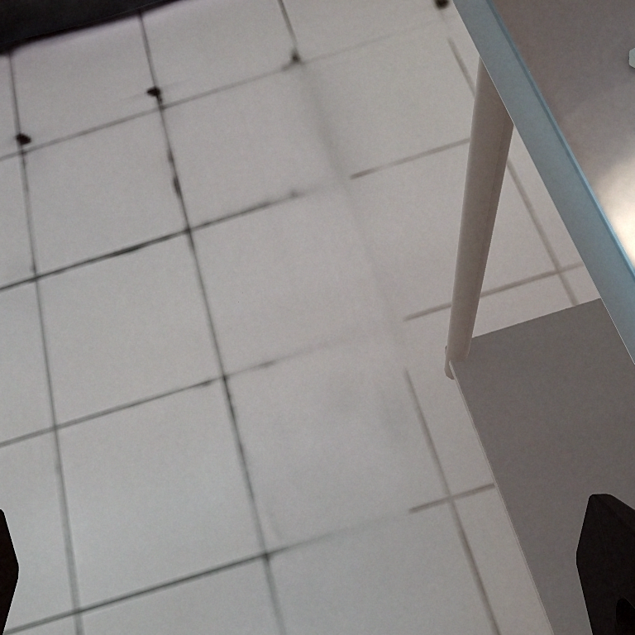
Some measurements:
Checking: how far is pixel <7, 594> from my camera right now?
It's roughly 0.110 m from the lens.
What's the camera depth reading for pixel <592, 529>?
Around 0.106 m.
Quick sanity check: pixel <603, 552> more than 0.2 m out from the camera?
no
how far is pixel <592, 529> from pixel <603, 552> in real life
The distance is about 0.004 m.
What is the distance between pixel <628, 620> and pixel <615, 561>, measured point to point?
Somewhere around 0.008 m.
If I'm looking through this camera, how far away is pixel <590, 601>?
Close to 0.106 m.
0.17 m: is pixel <628, 620> farther than that from the camera?
no
